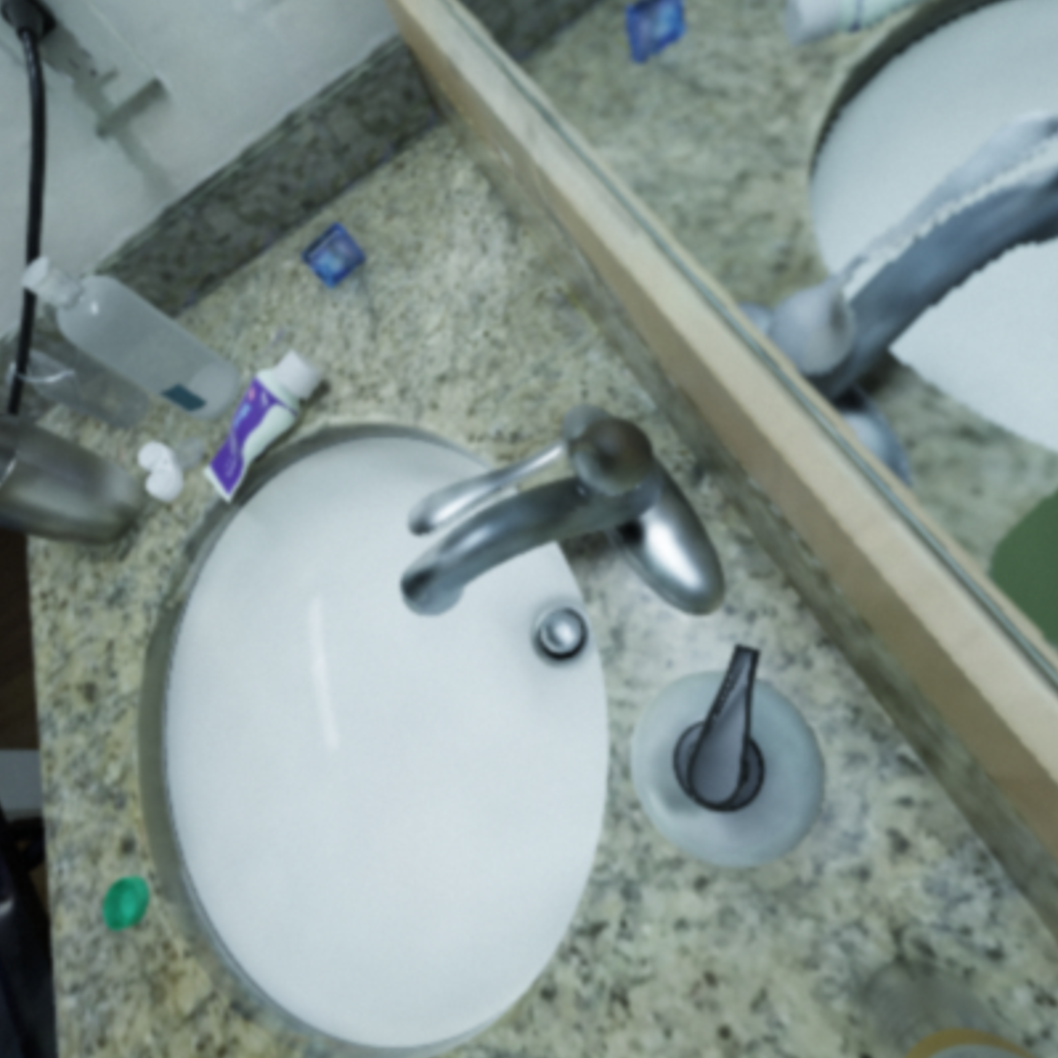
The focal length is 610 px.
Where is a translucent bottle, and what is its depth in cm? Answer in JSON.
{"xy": [181, 377], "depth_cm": 50.2}
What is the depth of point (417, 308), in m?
0.51
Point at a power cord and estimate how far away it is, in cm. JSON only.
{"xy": [35, 115], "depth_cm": 39.7}
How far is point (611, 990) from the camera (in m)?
0.30
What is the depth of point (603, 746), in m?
0.48
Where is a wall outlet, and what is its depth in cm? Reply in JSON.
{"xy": [104, 78], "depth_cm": 45.7}
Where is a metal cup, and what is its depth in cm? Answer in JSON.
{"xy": [41, 499], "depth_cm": 46.0}
